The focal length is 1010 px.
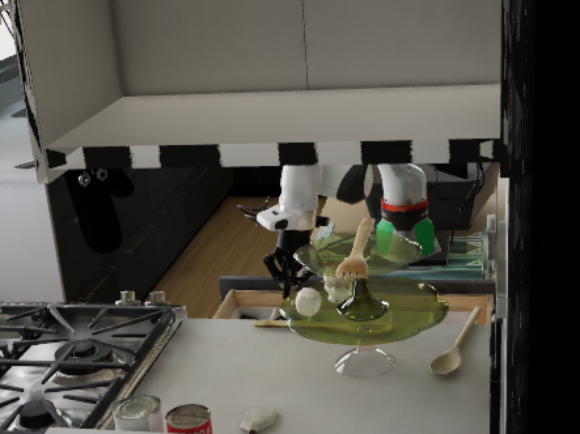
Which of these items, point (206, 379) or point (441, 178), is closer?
point (206, 379)

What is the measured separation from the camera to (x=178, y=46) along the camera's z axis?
1.58 meters

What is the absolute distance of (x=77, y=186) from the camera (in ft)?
5.35

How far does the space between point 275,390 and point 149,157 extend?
60.5cm

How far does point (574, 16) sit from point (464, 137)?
0.605 feet

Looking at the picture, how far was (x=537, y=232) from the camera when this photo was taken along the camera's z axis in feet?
4.18

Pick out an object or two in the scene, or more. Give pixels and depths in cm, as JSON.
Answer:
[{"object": "glass stand", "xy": [381, 256], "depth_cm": 175.7}, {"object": "stove grate", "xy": [63, 313], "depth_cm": 211.4}]

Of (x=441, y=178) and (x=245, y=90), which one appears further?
(x=441, y=178)

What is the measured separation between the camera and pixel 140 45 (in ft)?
5.22

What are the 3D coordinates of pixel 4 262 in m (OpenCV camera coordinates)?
(-1.008, 0.160, 3.520)

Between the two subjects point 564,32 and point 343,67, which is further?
point 343,67

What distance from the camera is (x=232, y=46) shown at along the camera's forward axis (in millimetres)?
1563

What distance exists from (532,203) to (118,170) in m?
0.67

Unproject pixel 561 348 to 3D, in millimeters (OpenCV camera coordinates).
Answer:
(353, 172, 1318)

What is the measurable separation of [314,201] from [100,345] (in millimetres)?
561

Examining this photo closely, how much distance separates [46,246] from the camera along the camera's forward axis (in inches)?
136.45

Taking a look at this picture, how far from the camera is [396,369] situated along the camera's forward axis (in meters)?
1.84

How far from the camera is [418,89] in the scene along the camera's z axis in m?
1.51
